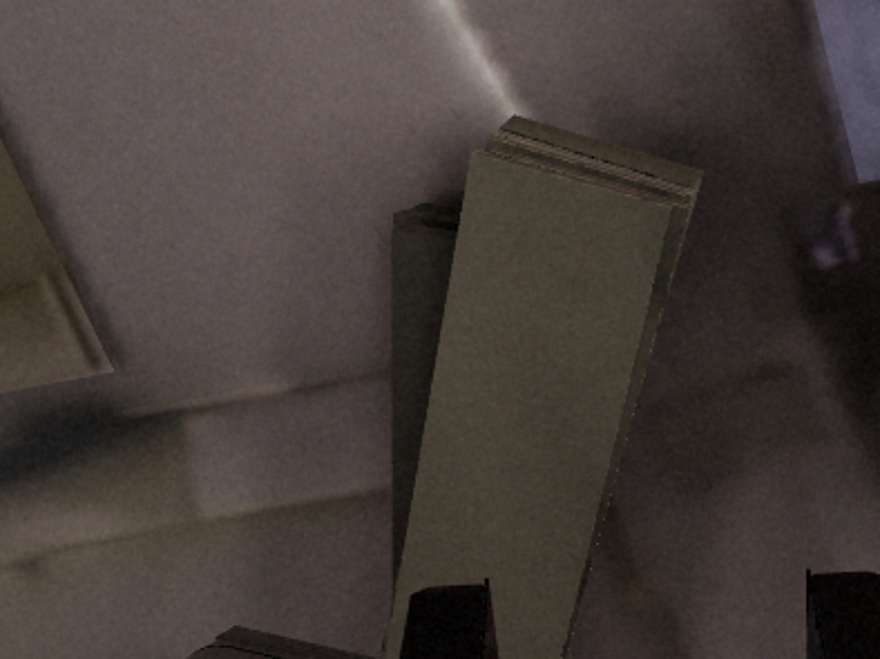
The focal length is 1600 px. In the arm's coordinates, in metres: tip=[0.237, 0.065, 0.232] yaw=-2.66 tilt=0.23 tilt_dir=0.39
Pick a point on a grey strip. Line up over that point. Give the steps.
Grey strip: at (517, 427)
Spot straight below the gripper: (803, 107)
Gap right in the picture ≈ -0.053 m
Gap up in the picture ≈ -0.057 m
Picture right, in the arm's axes = (cos(yaw), sin(yaw)) = (cos(-2.66), sin(-2.66)) = (-0.886, -0.463)
Picture up, in the arm's axes = (-sin(yaw), cos(yaw)) = (0.463, -0.886)
Move = gap right · picture right + gap up · picture up = -0.053 · (-0.886, -0.463) + (-0.057) · (0.463, -0.886) = (0.021, 0.075) m
New position = tip + move = (0.237, 0.065) + (0.021, 0.075) = (0.258, 0.140) m
Distance to move = √(0.021² + 0.075²) = 0.078 m
Lined up before the move (within 0.02 m)? 0.078 ≥ 0.02, so no
